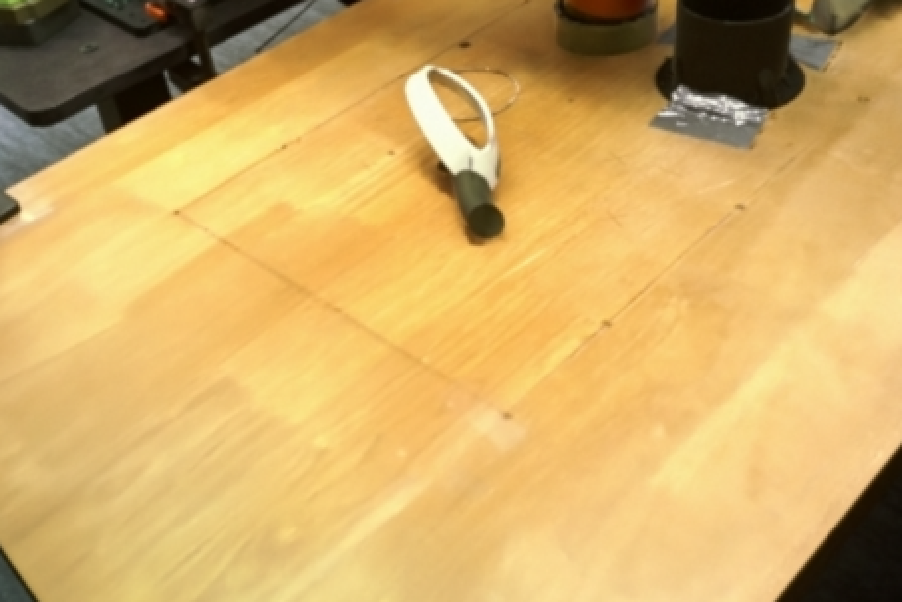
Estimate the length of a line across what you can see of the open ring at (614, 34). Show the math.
Real size ~ 8.3 cm
Edges: (554, 23), (659, 27)
Size in pixels = sqrt((659 - 554)**2 + (27 - 23)**2) = 105 px
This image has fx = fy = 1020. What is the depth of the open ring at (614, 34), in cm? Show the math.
Distance from the camera = focal length * real size / size in pixels = 1020 * 8.3 / 105 = 80.6 cm
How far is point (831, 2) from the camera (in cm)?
76.6
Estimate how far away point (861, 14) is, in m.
0.780
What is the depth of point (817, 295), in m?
0.562
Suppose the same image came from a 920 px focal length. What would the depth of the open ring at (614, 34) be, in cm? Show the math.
Distance from the camera = focal length * real size / size in pixels = 920 * 8.3 / 105 = 72.7 cm
